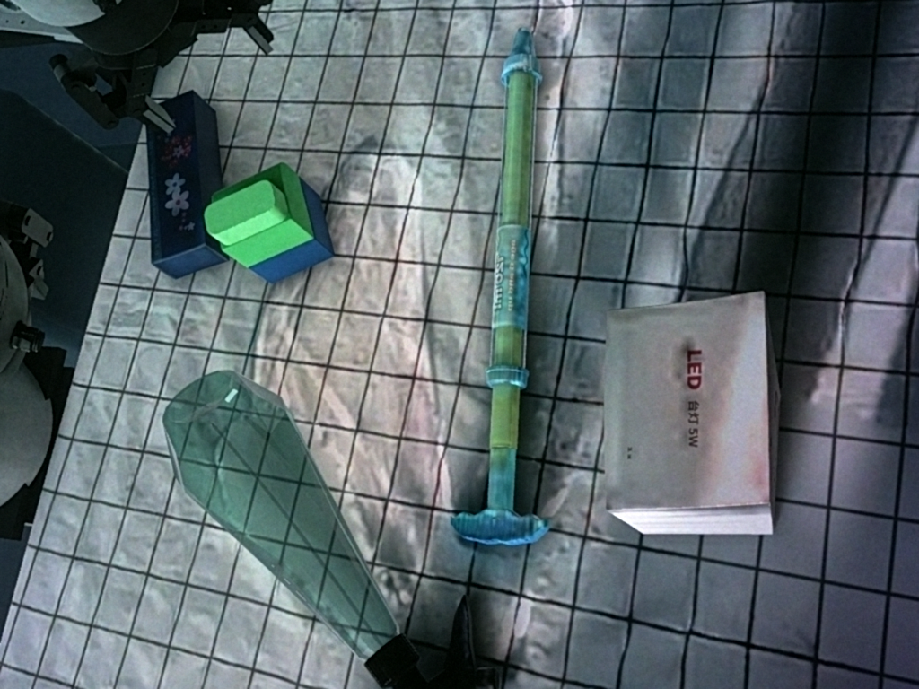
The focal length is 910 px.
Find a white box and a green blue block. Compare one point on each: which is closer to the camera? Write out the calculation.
White box: pixel (669, 371), depth ~ 42.7 cm
Green blue block: pixel (276, 225), depth ~ 69.7 cm
Comparison: 42.7 < 69.7
Closer: white box
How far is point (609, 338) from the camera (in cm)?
43.9
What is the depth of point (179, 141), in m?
0.81
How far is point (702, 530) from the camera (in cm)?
57.4
